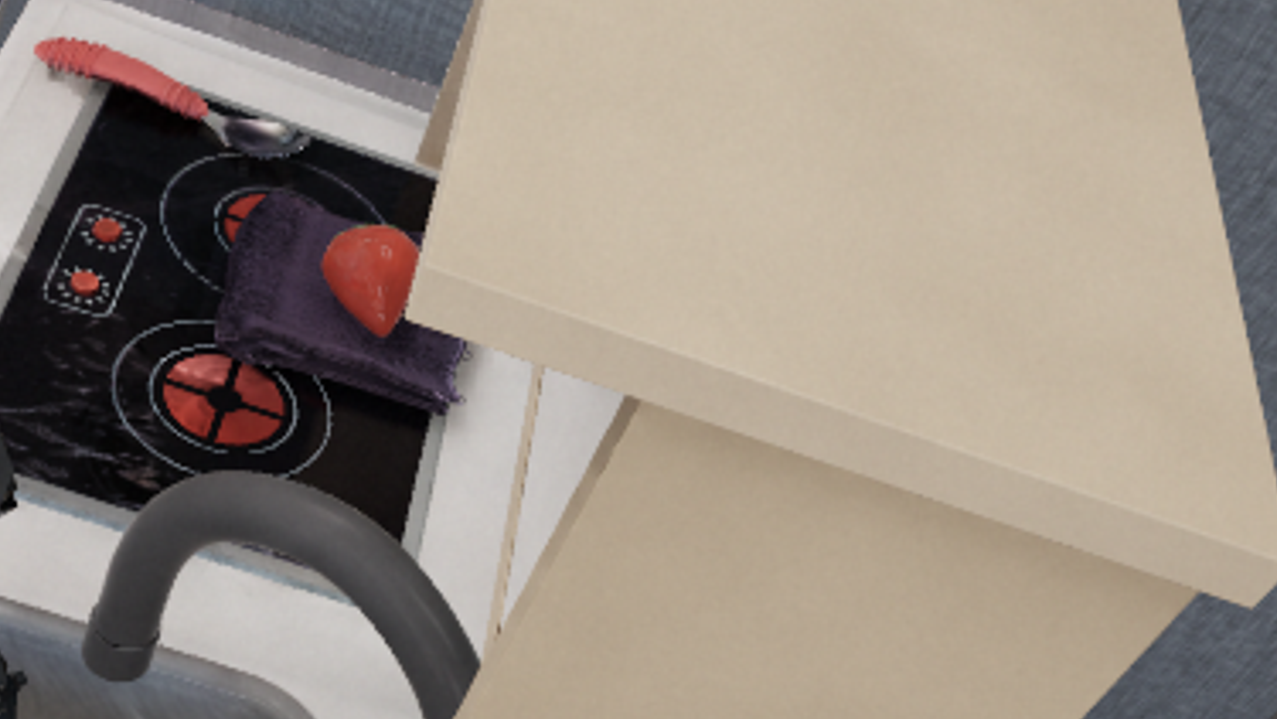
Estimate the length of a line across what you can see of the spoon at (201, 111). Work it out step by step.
Physical span ~ 12.8 cm
Edges: (42, 41), (295, 152)
Span in the image = sqrt((295 - 42)**2 + (152 - 41)**2) = 276 px
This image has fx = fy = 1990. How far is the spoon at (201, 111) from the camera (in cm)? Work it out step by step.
Distance = focal length * physical span / span in the image = 1990 * 12.8 / 276 = 92.3 cm
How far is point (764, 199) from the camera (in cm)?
25.9
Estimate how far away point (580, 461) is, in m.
0.357
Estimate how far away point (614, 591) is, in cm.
28.1
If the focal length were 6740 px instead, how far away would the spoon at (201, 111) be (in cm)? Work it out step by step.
Distance = focal length * physical span / span in the image = 6740 * 12.8 / 276 = 312.6 cm
